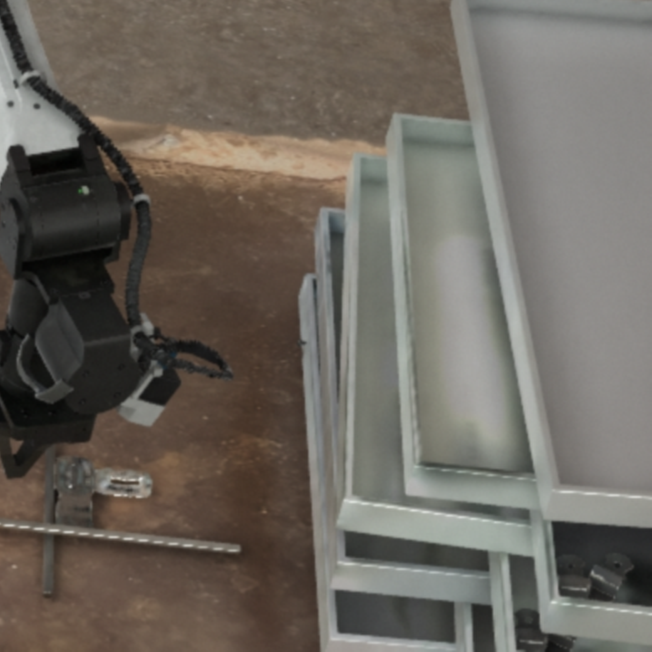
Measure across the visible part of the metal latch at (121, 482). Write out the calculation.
True size ≈ 4.6 cm
Edges: (93, 480), (152, 485)
Apparent size = √((152 - 93)² + (485 - 480)²) = 59 px
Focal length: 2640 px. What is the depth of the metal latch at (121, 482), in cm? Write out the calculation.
Depth = focal length · true size / apparent size = 2640 · 4.6 / 59 = 205.8 cm
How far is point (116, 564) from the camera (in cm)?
203.0
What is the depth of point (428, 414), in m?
1.900
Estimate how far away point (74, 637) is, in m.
1.967
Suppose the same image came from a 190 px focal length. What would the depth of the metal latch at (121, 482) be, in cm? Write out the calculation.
Depth = focal length · true size / apparent size = 190 · 4.6 / 59 = 14.8 cm
